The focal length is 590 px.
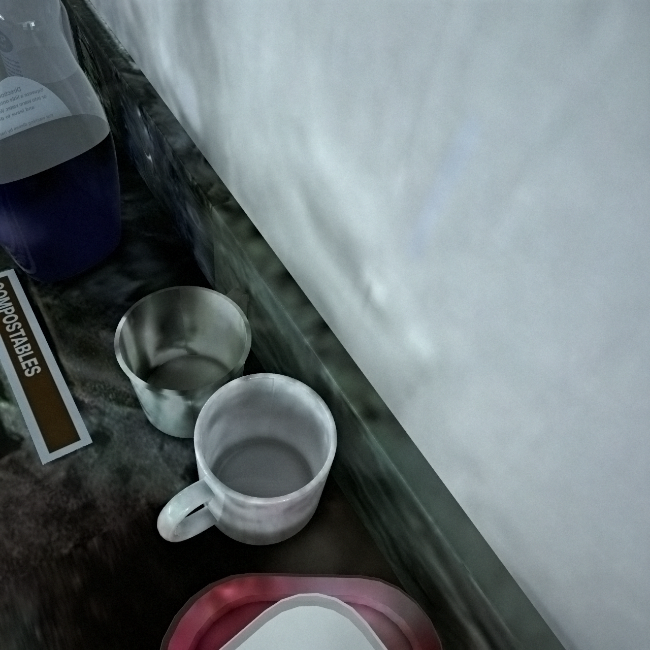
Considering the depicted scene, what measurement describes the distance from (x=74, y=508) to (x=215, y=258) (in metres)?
0.207

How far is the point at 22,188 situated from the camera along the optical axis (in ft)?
1.343

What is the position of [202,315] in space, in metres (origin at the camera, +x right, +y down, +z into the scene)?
(-0.089, -0.007, 0.428)

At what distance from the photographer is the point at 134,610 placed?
1.169 feet

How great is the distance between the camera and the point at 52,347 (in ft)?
1.497

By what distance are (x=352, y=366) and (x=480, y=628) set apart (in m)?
0.157

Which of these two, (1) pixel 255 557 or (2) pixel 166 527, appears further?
(1) pixel 255 557

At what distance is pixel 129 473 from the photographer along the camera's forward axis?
0.405 metres

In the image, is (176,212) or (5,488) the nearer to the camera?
(5,488)

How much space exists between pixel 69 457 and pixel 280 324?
0.173 metres

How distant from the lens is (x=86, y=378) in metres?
0.444

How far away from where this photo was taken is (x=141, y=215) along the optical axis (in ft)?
1.807

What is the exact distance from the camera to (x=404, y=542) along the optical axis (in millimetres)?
353

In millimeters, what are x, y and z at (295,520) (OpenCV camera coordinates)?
(-18, 117, 352)

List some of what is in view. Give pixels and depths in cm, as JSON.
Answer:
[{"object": "steel cup", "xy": [213, 340], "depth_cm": 44.8}, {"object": "white mug", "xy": [277, 433], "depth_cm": 41.5}]

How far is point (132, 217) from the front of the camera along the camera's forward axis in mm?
548

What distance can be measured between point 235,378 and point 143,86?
0.927 ft

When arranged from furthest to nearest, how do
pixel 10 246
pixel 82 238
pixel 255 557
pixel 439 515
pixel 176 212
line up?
1. pixel 176 212
2. pixel 82 238
3. pixel 10 246
4. pixel 255 557
5. pixel 439 515
